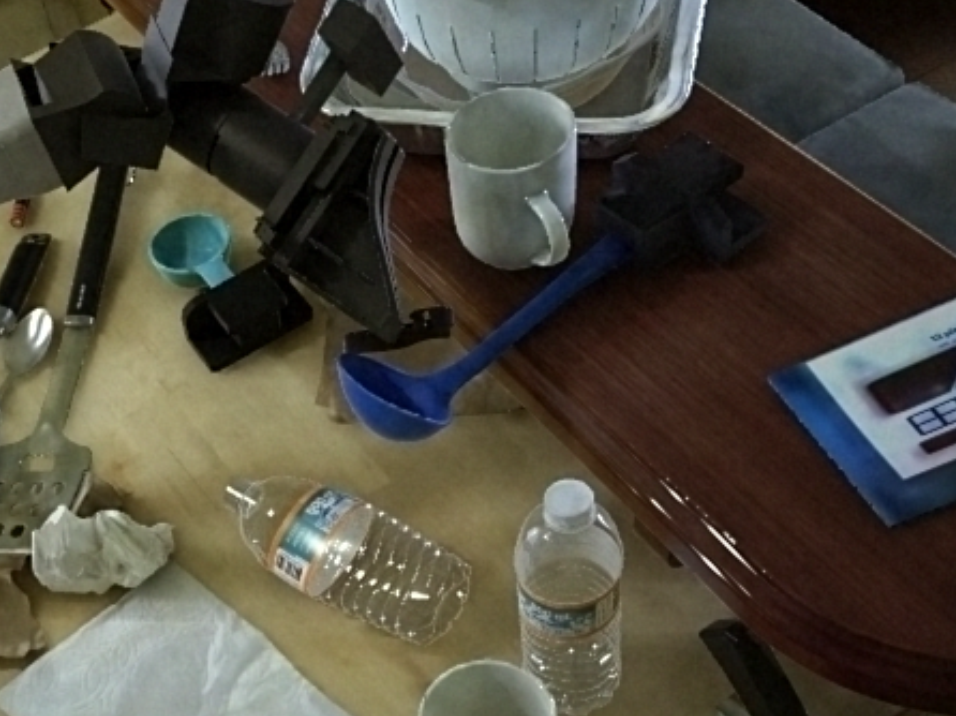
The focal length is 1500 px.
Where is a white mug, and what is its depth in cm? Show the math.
Pixel: (515, 163)
Edges: (510, 88), (510, 269)
Apparent size = 269 - 88 = 181 px
True size ≈ 11.7 cm
Distance from the camera = focal length · true size / apparent size = 1500 · 11.7 / 181 = 97.0 cm
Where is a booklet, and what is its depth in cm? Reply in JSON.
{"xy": [933, 416], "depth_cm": 88.3}
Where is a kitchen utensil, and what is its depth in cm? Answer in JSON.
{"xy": [18, 292], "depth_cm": 129.6}
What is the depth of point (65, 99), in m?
0.87
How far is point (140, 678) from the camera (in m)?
1.06
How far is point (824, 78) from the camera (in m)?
2.00
